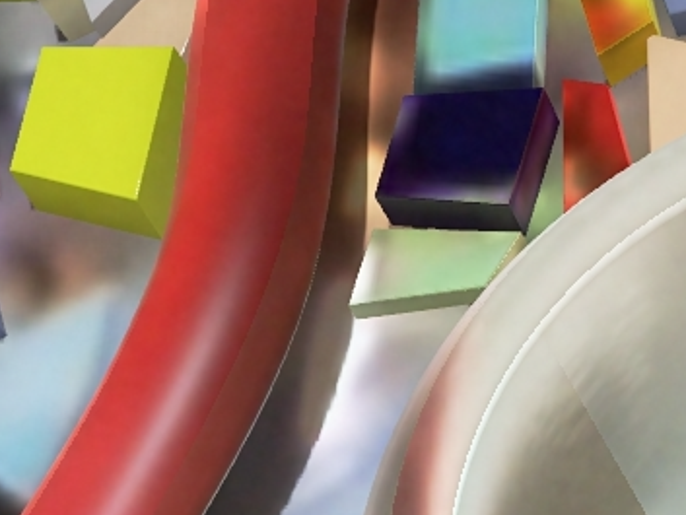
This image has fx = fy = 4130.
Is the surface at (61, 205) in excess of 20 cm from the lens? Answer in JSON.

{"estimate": true}

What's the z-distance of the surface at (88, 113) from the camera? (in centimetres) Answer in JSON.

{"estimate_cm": 42.3}

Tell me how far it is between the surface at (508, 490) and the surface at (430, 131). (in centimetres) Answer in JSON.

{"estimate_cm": 9.3}

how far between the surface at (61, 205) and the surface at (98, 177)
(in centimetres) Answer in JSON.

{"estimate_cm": 0.9}

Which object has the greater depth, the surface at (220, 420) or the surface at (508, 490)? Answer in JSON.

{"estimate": "surface at (220, 420)"}

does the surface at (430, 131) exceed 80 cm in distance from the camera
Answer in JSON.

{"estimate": false}

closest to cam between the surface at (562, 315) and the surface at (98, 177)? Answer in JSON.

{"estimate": "surface at (562, 315)"}

